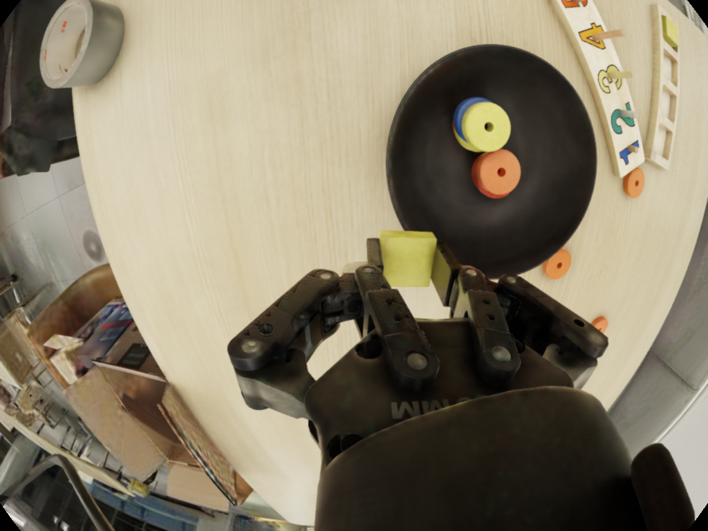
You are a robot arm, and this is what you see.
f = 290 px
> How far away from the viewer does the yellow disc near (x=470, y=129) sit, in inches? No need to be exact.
7 in
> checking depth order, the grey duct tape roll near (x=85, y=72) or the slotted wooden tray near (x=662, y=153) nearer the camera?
the grey duct tape roll
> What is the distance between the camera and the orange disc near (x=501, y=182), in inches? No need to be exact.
8 in
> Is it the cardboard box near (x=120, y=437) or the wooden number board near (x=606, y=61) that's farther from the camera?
the cardboard box
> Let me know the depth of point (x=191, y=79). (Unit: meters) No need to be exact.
0.19 m
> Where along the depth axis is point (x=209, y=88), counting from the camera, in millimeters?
198 mm
